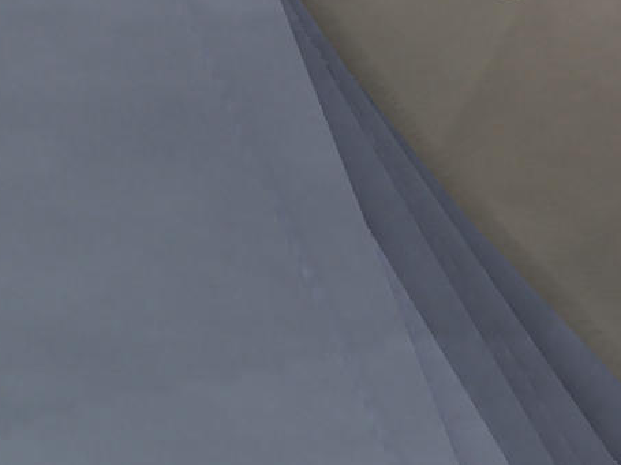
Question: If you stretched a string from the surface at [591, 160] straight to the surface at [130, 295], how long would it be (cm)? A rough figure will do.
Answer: roughly 12 centimetres

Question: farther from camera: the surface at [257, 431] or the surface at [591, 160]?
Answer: the surface at [591, 160]

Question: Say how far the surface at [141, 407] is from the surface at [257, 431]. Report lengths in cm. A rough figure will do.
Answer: roughly 2 centimetres

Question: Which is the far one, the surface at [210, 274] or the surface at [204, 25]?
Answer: the surface at [204, 25]

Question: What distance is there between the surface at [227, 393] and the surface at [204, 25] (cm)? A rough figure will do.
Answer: roughly 12 centimetres

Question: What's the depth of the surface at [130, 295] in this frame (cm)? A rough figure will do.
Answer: roughly 40 centimetres

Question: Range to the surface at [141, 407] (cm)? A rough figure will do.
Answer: roughly 38 centimetres

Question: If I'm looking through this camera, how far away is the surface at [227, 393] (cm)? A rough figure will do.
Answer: roughly 38 centimetres

